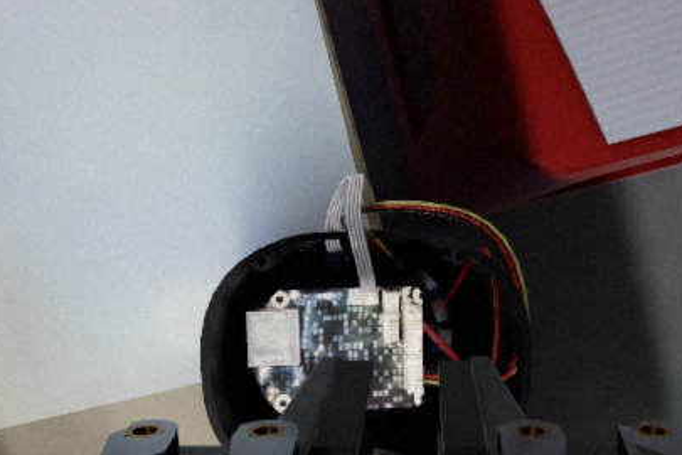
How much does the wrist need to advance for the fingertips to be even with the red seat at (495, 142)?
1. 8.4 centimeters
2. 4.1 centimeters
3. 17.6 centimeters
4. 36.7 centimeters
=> 4. 36.7 centimeters
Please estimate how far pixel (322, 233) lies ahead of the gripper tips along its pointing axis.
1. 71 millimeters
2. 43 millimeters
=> 2. 43 millimeters
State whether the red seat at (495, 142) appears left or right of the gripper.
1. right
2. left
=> 1. right
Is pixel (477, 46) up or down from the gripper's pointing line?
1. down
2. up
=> 2. up
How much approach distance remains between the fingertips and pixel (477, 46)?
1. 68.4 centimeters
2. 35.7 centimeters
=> 2. 35.7 centimeters
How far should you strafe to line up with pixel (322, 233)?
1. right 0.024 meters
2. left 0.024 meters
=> 2. left 0.024 meters
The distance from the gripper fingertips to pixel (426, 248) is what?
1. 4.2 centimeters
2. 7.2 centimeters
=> 2. 7.2 centimeters
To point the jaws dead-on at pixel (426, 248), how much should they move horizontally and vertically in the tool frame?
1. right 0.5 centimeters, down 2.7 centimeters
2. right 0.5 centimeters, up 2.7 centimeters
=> 2. right 0.5 centimeters, up 2.7 centimeters
